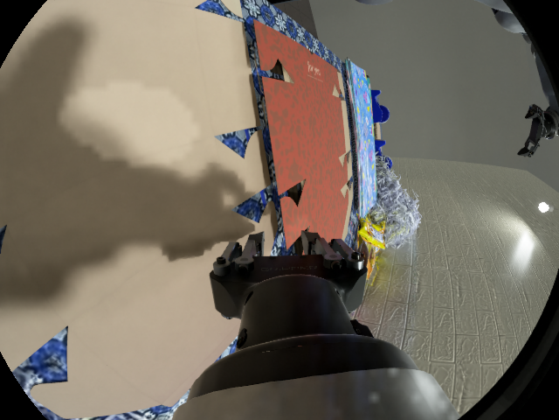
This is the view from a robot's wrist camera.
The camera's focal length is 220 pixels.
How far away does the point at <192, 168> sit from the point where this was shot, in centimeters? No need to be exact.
About 16 cm.
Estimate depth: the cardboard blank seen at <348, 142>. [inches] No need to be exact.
20 in or so.
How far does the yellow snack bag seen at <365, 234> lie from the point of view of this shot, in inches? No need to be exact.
28 in.
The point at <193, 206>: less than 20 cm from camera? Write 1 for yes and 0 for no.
1
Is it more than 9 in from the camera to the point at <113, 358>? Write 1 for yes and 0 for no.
0
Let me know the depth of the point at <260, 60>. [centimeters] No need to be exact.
It's roughly 19 cm from the lens.
